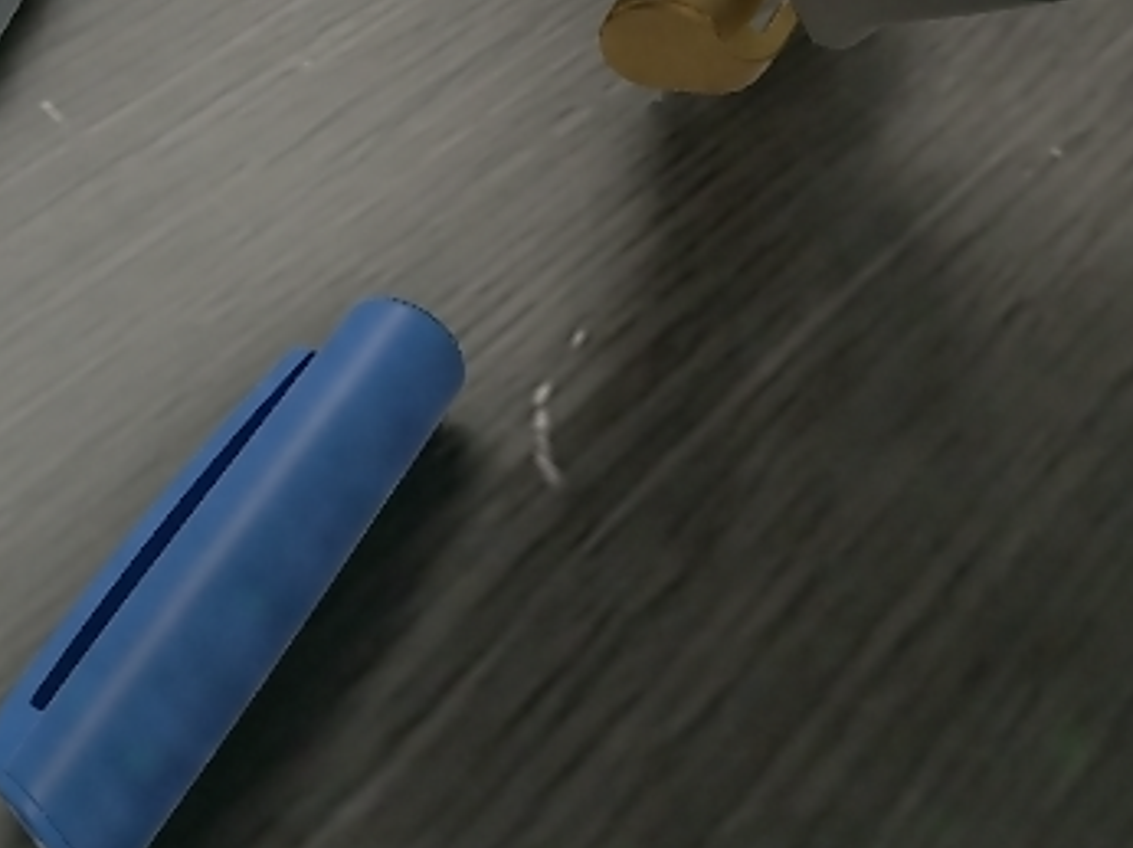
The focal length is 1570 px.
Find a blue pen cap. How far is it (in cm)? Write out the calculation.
Pixel: (191, 604)
Opposite edges: (30, 837), (411, 304)
Size in pixels = √((411 - 30)² + (837 - 304)²) = 655 px
True size ≈ 5.6 cm
Distance = focal length · true size / size in pixels = 1570 · 5.6 / 655 = 13.4 cm
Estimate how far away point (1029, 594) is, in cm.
14.4
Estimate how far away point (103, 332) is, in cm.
15.9
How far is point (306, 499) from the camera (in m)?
0.13
